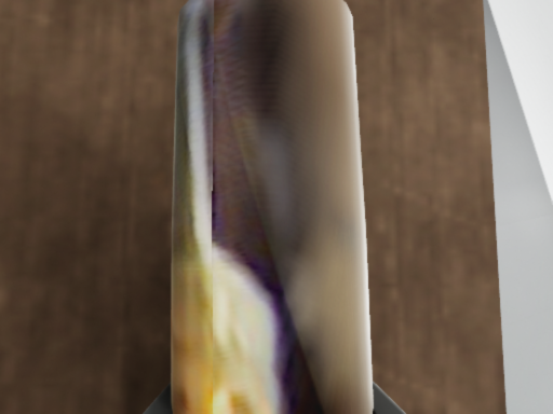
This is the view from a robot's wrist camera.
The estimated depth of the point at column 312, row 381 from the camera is 8 centimetres.
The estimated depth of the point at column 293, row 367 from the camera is 8 centimetres.
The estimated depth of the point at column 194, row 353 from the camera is 8 centimetres.
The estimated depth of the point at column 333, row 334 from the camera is 8 centimetres.
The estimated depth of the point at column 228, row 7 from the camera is 9 centimetres.
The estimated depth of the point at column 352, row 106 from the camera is 9 centimetres.
